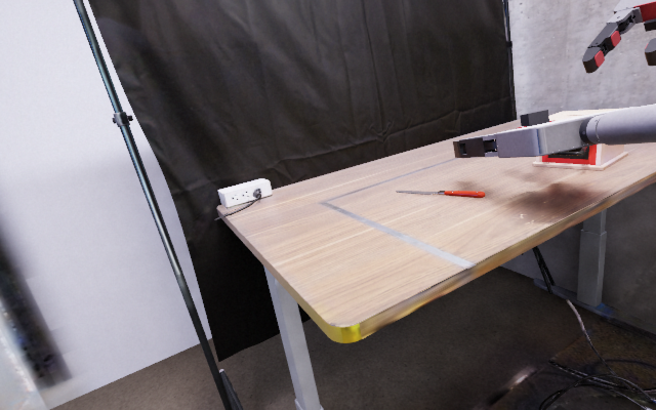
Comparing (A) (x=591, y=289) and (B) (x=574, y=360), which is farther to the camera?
(A) (x=591, y=289)

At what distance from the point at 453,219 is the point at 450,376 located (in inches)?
39.85

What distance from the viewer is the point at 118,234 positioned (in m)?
1.572

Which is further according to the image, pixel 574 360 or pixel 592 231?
pixel 592 231

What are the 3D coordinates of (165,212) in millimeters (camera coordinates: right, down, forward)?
(-763, 36, 1649)

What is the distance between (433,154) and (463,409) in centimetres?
90.5

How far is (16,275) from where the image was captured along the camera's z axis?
1427 millimetres

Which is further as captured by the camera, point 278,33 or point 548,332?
point 548,332

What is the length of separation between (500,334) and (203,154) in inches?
56.65

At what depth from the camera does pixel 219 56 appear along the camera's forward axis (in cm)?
94.6

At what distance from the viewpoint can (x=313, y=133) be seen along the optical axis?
1.130m

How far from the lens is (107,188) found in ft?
4.981

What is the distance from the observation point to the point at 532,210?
24.73 inches

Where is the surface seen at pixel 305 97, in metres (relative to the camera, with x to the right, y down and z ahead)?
(-0.068, -0.333, 1.090)

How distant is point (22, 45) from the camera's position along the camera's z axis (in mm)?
1303

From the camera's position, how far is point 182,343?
5.934 feet

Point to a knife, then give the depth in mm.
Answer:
(467, 193), 742 mm

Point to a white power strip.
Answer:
(233,197)

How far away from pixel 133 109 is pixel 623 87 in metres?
1.652
